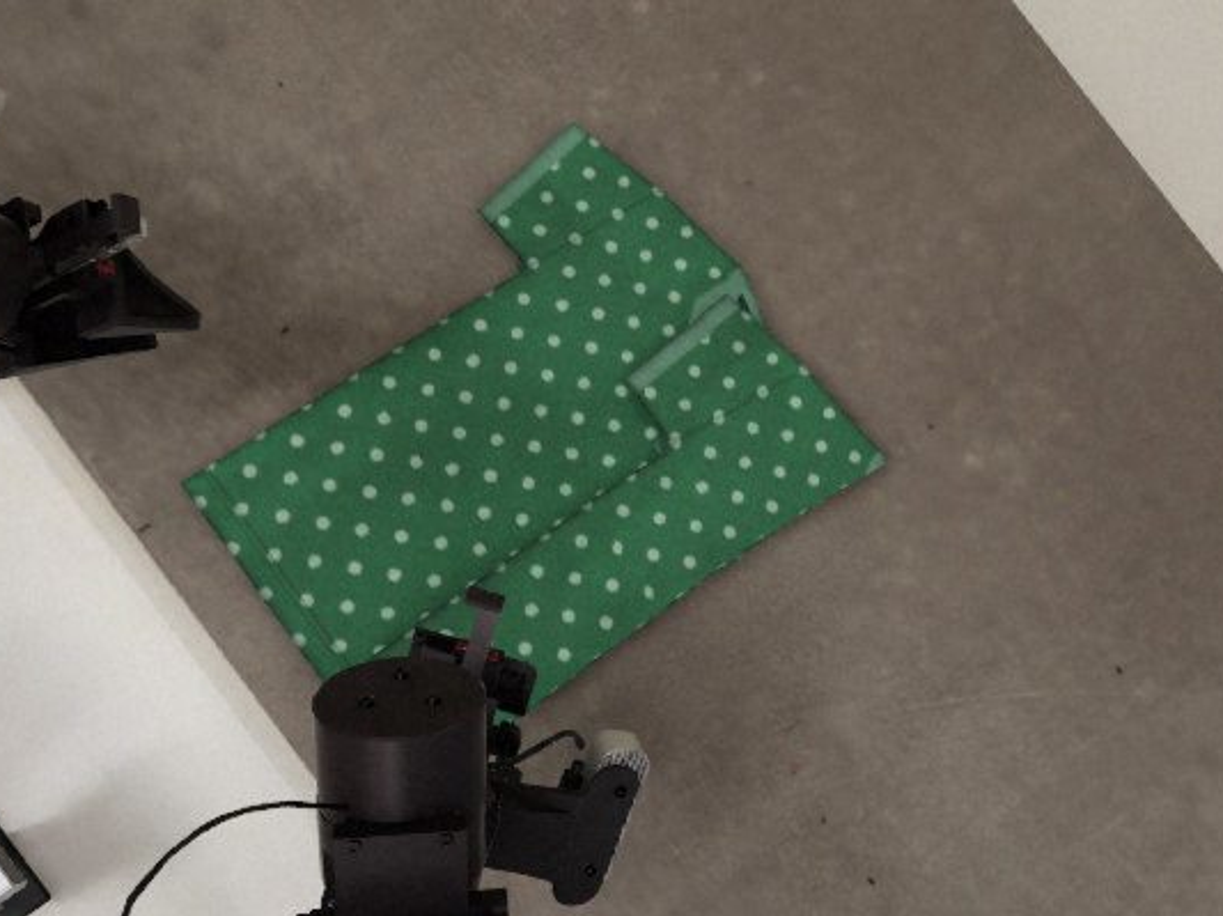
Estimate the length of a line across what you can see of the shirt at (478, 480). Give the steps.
Real span ≈ 39.8 cm
Edges: (284, 627), (749, 277)
Apparent span = √((749 − 284)² + (627 − 277)²) = 582 px
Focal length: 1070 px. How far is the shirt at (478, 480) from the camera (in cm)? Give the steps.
Depth = focal length × real span / apparent span = 1070 × 39.8 / 582 = 73.2 cm
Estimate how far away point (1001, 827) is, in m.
0.74
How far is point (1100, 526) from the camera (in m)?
0.79
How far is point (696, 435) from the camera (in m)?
0.74
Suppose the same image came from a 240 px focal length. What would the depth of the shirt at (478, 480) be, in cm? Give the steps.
Depth = focal length × real span / apparent span = 240 × 39.8 / 582 = 16.4 cm
